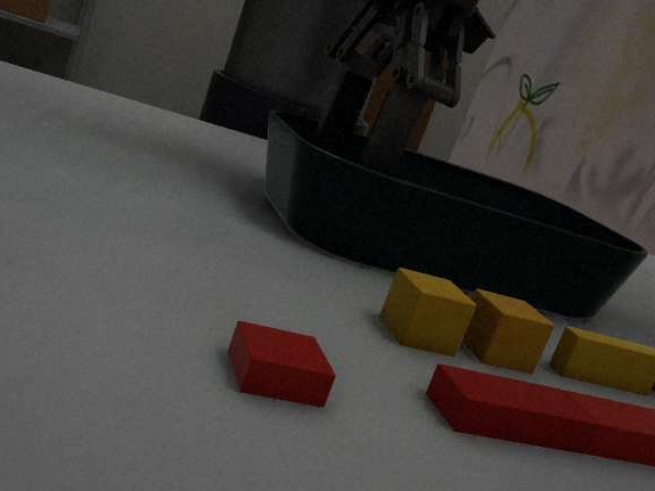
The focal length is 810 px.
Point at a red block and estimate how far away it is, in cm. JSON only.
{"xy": [566, 430], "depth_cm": 30.1}
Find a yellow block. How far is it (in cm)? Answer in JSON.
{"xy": [639, 371], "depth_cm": 40.3}
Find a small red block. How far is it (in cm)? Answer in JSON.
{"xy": [292, 376], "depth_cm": 26.0}
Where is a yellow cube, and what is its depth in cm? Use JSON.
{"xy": [499, 338], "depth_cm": 36.5}
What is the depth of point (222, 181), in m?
0.542
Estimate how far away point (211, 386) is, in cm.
25.4
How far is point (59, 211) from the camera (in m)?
0.365
